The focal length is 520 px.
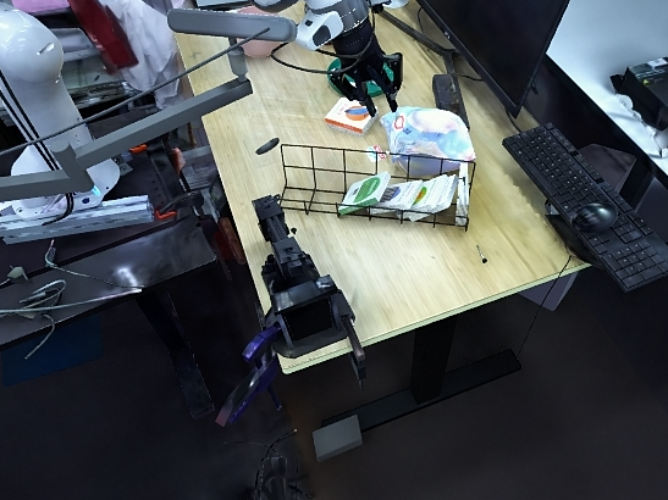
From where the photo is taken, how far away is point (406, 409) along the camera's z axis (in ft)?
5.163

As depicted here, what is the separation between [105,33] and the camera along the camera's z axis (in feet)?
5.368

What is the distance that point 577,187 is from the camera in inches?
40.21

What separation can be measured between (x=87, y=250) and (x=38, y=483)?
86.9 cm

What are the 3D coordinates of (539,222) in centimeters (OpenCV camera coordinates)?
(43.0, -5.8, 106.5)

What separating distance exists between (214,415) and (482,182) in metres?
1.096

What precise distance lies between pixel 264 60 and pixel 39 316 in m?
0.869

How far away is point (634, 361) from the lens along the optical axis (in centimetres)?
163.3

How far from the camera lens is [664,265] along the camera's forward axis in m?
0.886

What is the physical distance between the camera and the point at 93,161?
72.6 centimetres

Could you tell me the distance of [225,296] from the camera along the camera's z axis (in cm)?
193.1

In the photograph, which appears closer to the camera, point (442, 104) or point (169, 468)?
point (442, 104)

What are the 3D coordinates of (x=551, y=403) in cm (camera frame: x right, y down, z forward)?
(68.9, 48.5, 157.3)

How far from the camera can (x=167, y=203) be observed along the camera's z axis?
47.21 inches

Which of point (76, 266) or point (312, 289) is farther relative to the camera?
point (76, 266)

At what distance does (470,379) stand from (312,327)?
891 mm

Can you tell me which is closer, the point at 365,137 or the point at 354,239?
the point at 354,239

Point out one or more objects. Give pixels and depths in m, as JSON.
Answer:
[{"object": "black keyboard", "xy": [580, 185], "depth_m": 1.021}, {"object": "black monitor", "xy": [500, 38], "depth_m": 1.185}, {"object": "black block", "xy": [445, 88], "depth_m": 1.317}]
